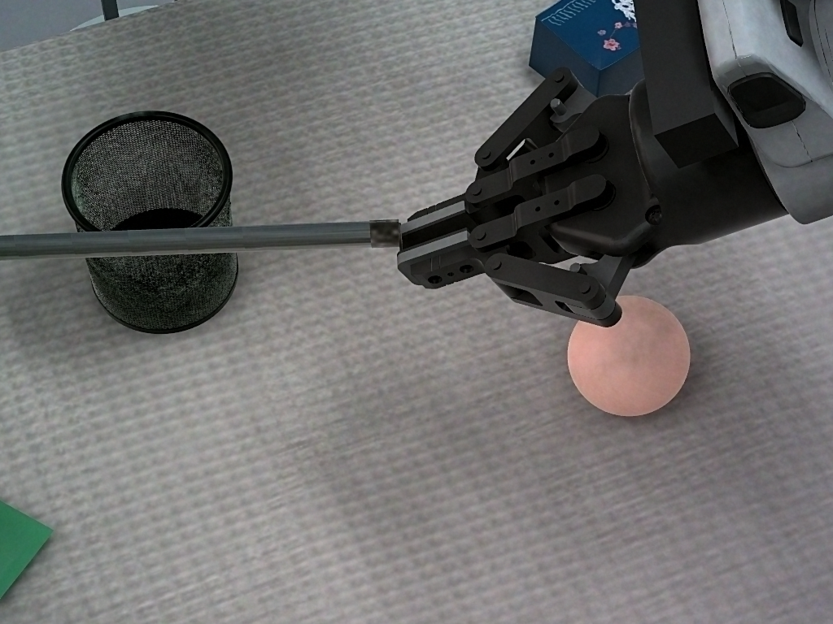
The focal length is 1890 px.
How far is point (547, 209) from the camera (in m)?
0.811
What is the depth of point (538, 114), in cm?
84.5
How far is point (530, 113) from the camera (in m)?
0.848
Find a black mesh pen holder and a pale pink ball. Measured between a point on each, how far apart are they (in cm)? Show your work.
Black mesh pen holder: at (217, 209), depth ≈ 93.7 cm
Pale pink ball: at (608, 365), depth ≈ 94.1 cm
Difference in the image plane ≈ 20.9 cm
Depth difference = 94.1 − 93.7 = 0.4 cm
Distance = √(difference in the image plane² + depth difference²) = √(20.9² + 0.4²) = 20.9 cm
